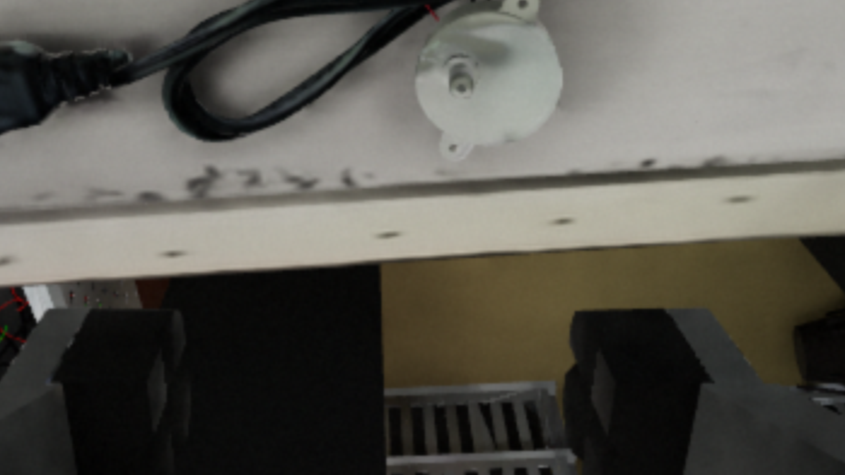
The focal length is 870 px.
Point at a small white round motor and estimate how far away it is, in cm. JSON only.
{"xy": [484, 68], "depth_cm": 20.5}
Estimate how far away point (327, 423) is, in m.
0.466
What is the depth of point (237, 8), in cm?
21.6
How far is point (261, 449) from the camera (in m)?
0.446
